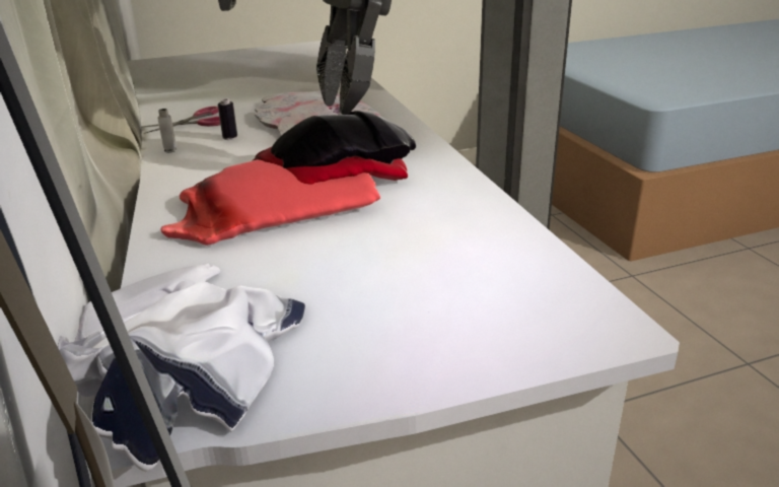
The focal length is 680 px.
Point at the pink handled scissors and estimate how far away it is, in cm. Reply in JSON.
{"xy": [199, 113], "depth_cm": 112.3}
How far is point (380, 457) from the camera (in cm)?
55.2
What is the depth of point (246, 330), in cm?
55.9
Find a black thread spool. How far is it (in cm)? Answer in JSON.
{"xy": [230, 134], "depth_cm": 102.2}
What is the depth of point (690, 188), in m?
2.071
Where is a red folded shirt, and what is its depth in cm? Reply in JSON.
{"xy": [379, 168], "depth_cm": 83.7}
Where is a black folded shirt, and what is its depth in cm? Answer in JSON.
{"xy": [383, 142], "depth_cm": 85.0}
